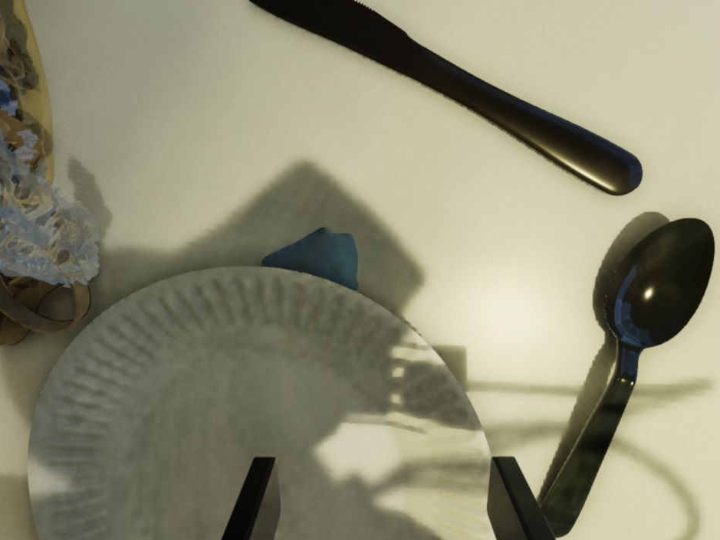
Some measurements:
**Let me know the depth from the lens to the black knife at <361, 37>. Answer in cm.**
17.5

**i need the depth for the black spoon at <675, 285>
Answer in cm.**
16.8

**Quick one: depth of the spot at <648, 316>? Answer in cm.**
17.3

